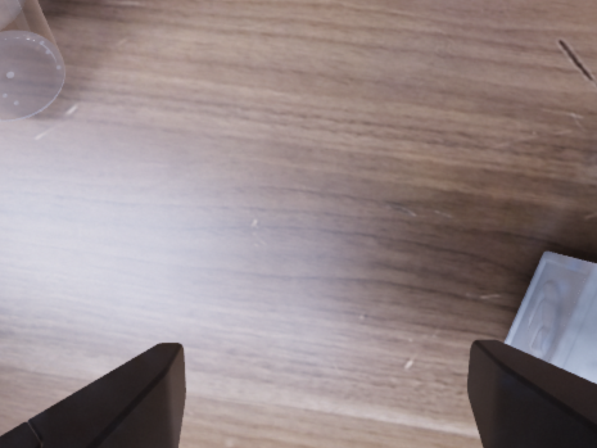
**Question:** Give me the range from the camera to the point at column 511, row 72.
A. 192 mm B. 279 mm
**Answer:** B.

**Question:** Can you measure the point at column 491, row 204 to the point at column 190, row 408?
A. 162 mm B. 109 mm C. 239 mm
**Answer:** A.

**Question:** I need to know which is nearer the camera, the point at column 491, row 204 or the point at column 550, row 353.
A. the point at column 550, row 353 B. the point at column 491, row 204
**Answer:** A.

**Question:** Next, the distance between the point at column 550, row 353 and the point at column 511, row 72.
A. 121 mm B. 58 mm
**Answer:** A.

